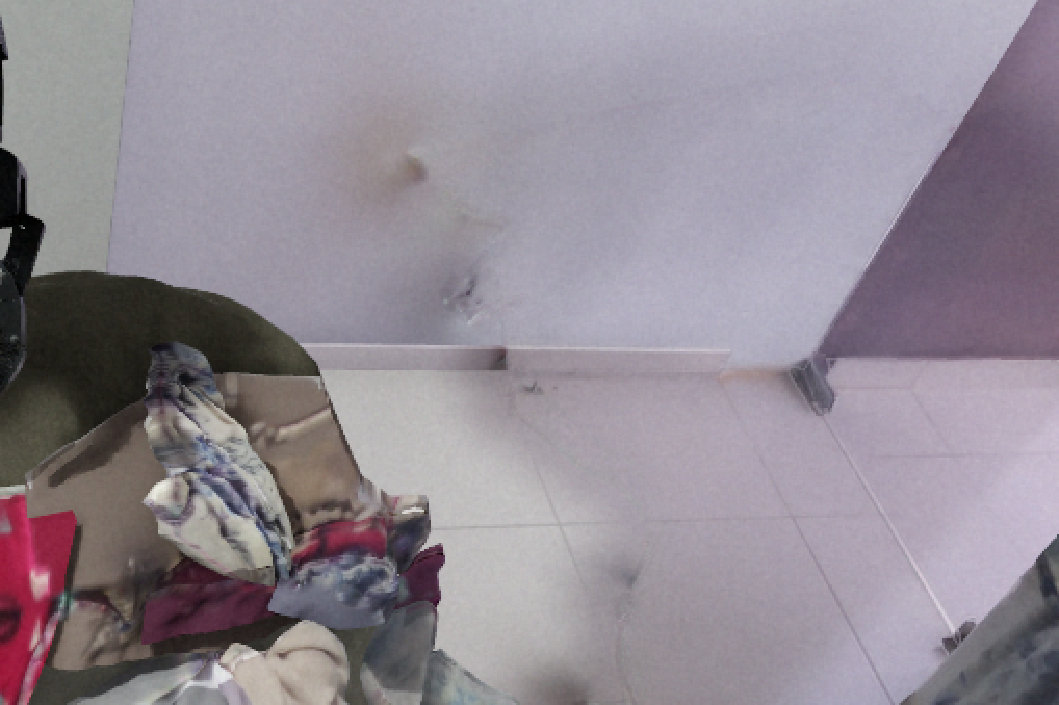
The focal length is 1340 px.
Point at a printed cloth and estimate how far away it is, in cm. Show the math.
Position in the image: (225, 525)
Edges: (144, 503), (251, 446)
Span in pixels = √((251 - 144)² + (503 - 446)²) = 121 px
True span ≈ 8.9 cm
Depth = focal length · true span / span in pixels = 1340 · 8.9 / 121 = 98.6 cm
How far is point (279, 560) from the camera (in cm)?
92.1
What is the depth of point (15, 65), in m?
2.396
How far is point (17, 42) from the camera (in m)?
2.364
